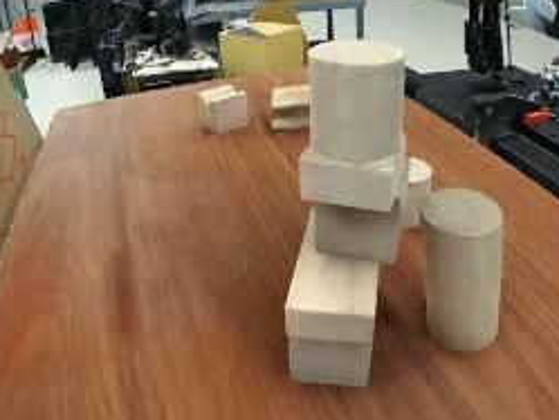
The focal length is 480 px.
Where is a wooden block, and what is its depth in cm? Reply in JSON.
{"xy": [360, 178], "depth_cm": 13.9}
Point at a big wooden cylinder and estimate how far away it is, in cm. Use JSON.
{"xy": [461, 320], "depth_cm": 16.5}
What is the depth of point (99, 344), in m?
0.192
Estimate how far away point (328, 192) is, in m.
0.146
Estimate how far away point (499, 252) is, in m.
0.155
